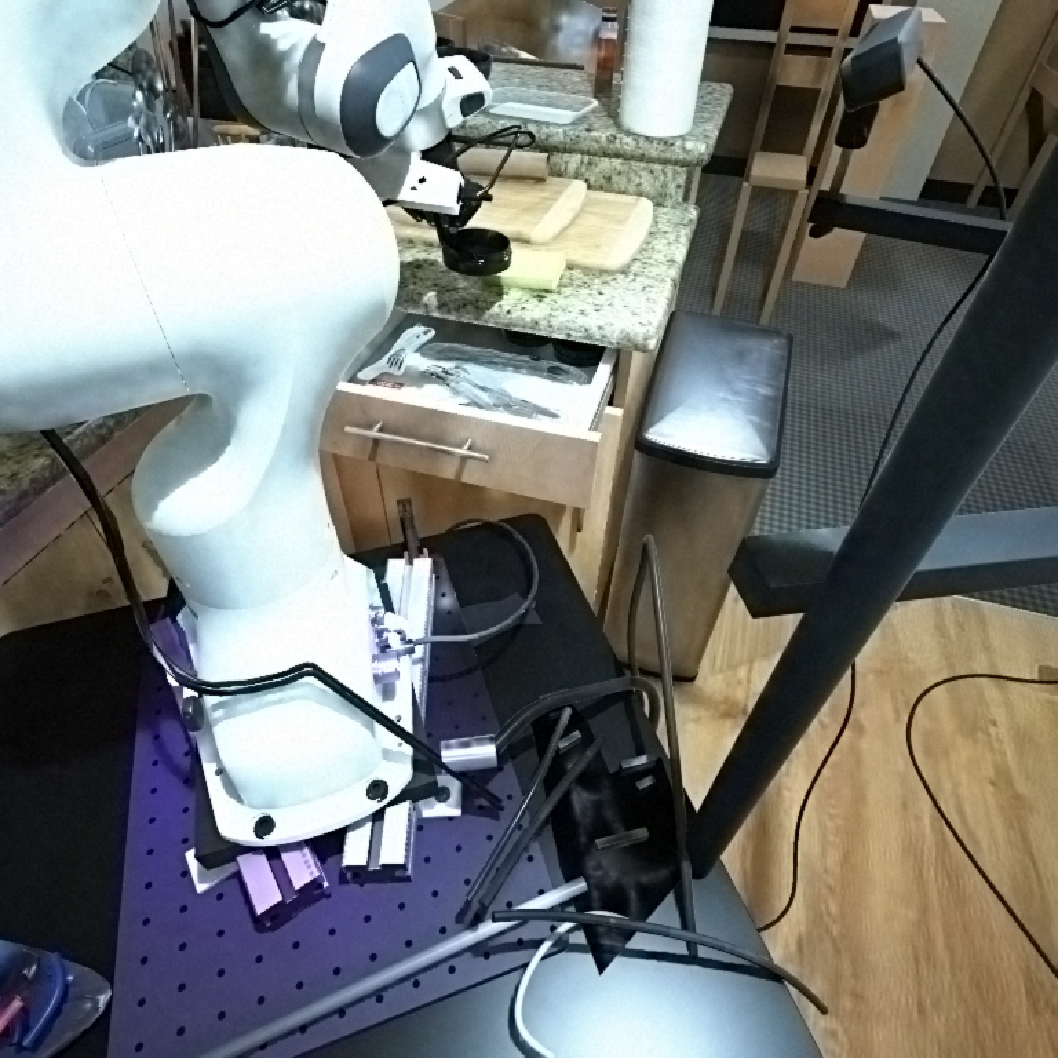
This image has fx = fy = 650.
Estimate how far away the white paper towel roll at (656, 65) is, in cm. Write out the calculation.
Real span ~ 13.4 cm
Edge pixels: (622, 62), (701, 70)
Span in pixels = sqrt((701 - 622)**2 + (70 - 62)**2) = 79 px
Depth = focal length * real span / span in pixels = 650 * 13.4 / 79 = 110.3 cm
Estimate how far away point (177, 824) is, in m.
0.521
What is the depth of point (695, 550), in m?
1.178
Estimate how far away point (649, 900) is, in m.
0.495
